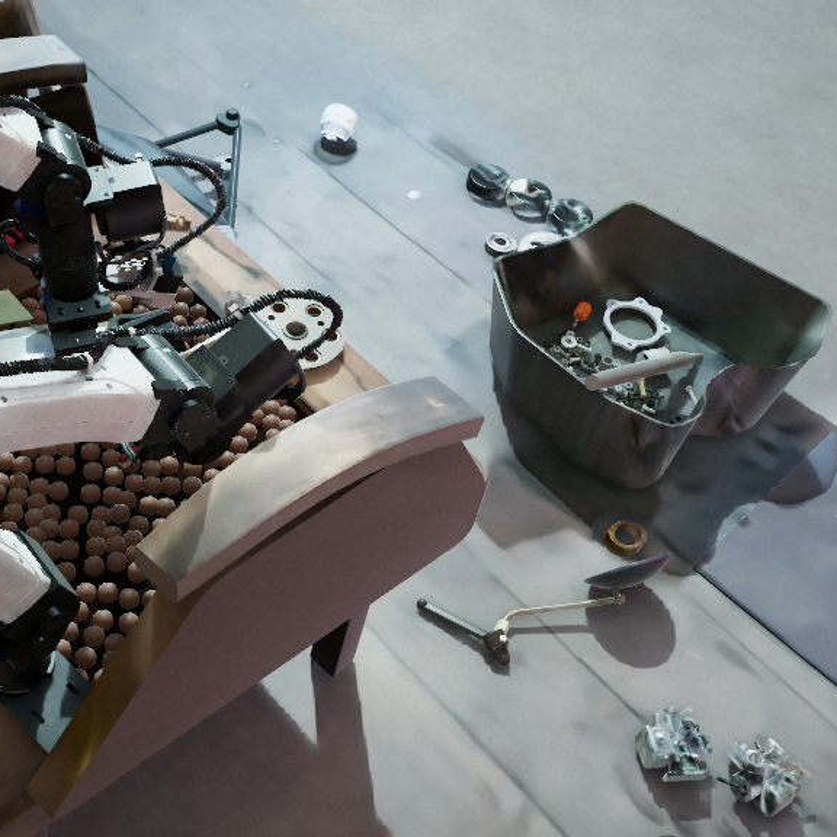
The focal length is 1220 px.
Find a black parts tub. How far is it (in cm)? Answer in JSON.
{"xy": [701, 286], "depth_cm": 202.9}
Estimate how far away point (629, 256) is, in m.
2.091
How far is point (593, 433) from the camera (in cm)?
181.2
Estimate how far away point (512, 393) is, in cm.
192.5
